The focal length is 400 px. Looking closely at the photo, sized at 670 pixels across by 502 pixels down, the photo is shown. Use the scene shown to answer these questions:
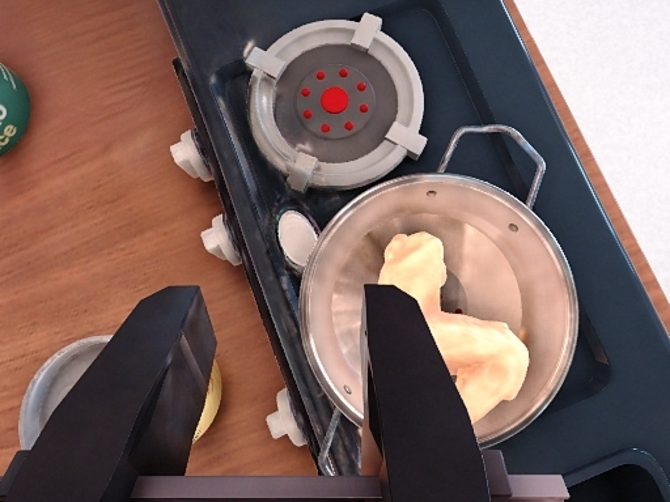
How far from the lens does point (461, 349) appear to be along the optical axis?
139mm

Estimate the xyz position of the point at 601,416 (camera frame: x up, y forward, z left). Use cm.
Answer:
(-6.9, 16.5, -11.0)

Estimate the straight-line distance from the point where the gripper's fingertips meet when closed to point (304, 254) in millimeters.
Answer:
78

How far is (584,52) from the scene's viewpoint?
3.149 feet

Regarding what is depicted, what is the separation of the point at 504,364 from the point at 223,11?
0.200 metres

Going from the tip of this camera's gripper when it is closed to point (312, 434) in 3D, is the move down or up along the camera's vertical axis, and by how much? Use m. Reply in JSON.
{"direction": "down", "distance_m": 0.065}

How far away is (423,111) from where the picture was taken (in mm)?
189

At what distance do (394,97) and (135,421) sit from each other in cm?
16.8

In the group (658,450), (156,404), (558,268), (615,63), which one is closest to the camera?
(156,404)

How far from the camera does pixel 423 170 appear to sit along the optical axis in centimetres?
18.5

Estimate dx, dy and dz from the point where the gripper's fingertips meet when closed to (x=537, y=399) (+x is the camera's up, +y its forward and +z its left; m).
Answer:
(-0.036, 0.040, -0.082)

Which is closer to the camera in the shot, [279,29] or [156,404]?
[156,404]

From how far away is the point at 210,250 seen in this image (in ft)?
0.620

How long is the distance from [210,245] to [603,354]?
0.180m

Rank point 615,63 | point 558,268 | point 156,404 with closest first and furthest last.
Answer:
1. point 156,404
2. point 558,268
3. point 615,63

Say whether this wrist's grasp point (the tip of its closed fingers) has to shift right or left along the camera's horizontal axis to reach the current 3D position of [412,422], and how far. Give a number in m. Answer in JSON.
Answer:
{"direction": "right", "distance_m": 0.025}

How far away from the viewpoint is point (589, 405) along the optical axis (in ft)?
0.545

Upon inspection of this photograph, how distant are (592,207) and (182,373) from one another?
0.180 m

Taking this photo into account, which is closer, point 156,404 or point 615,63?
point 156,404

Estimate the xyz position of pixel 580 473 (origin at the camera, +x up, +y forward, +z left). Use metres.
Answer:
(-0.090, 0.161, -0.099)

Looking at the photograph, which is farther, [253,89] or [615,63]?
[615,63]

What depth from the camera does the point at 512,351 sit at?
0.137 meters

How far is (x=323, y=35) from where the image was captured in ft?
0.622

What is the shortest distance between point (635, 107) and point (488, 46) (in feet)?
3.320

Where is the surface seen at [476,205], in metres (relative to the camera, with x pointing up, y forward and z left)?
(0.018, 0.155, -0.055)

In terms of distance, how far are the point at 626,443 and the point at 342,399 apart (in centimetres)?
12.3

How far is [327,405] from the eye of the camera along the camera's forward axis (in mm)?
168
